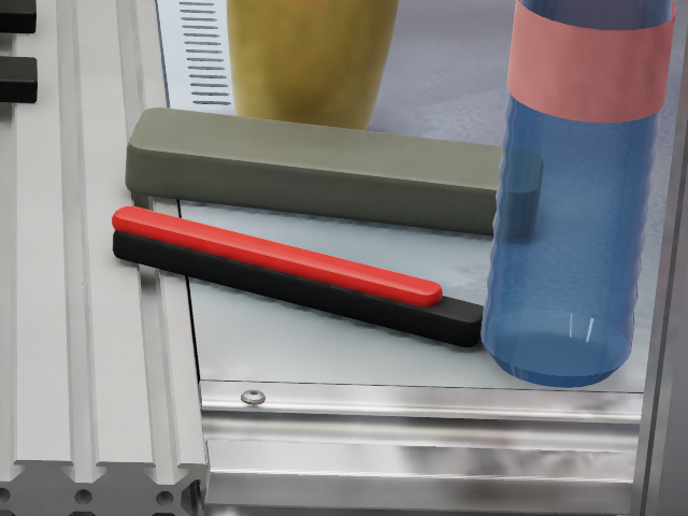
the water bottle at <560, 267> distance from lens = 1.24m
direct distance the spot at <427, 300>–the water bottle at <560, 267> = 0.07m
the grey case at <187, 166> depth value = 1.39m
the spot at <104, 446> range from camera = 1.19m
distance from camera to the spot at <87, 358> = 1.28m
